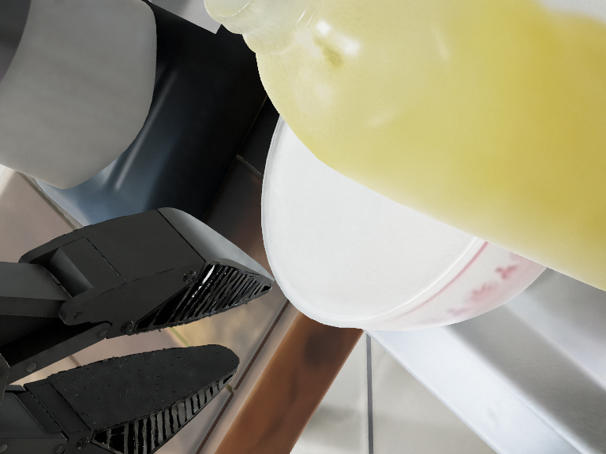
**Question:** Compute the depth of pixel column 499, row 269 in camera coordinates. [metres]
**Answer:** about 0.73 m

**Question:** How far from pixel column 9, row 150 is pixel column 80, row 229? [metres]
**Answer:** about 0.92 m

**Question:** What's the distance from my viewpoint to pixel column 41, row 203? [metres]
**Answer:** about 1.83 m

